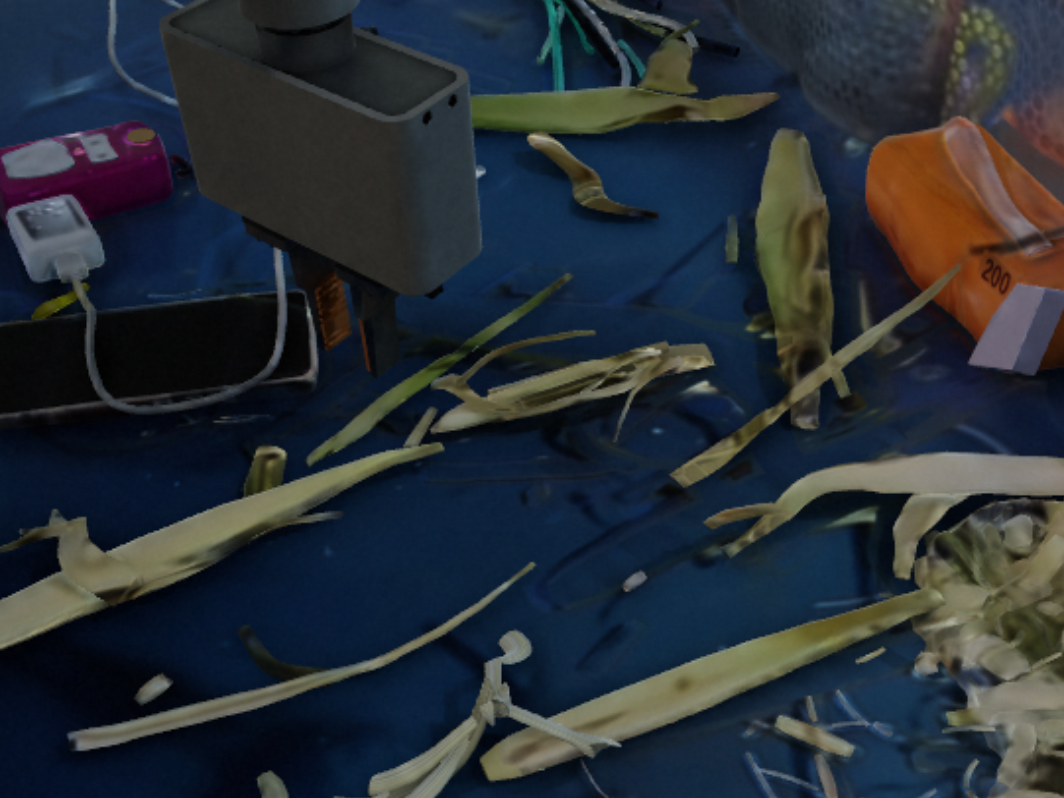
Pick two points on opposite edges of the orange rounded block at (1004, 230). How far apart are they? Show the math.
Physical size ≈ 8.4 cm
Endpoints: (938, 304), (1044, 187)
Size in pixels = sqrt((1044 - 938)^2 + (304 - 187)^2) = 158 px
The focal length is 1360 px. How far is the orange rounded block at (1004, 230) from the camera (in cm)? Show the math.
Depth = focal length * physical size / size in pixels = 1360 * 8.4 / 158 = 72.3 cm
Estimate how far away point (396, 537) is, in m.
0.61
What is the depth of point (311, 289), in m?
0.62
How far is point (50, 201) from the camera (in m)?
0.78
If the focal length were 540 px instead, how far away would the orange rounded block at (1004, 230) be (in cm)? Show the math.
Depth = focal length * physical size / size in pixels = 540 * 8.4 / 158 = 28.7 cm
